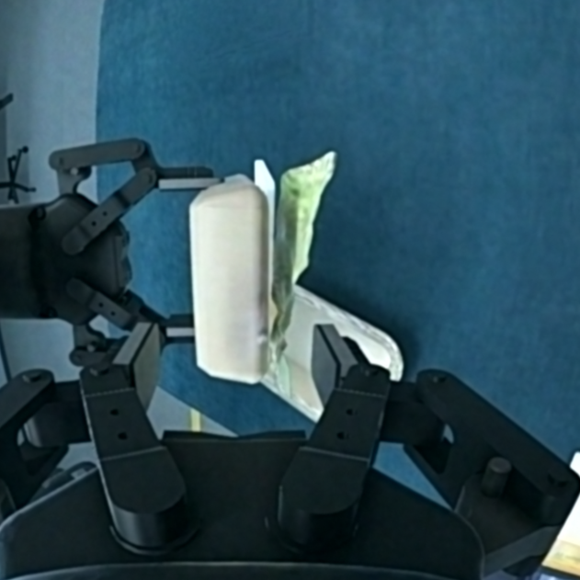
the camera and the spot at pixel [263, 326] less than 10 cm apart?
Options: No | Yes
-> No
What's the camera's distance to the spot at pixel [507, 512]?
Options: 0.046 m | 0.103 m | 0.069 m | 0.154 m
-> 0.069 m
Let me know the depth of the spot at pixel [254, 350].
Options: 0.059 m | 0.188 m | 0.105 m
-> 0.188 m
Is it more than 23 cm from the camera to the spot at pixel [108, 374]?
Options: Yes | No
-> No
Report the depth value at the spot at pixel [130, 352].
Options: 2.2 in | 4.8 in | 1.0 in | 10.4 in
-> 4.8 in
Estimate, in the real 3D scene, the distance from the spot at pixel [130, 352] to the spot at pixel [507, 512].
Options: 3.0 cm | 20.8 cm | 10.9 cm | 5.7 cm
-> 10.9 cm
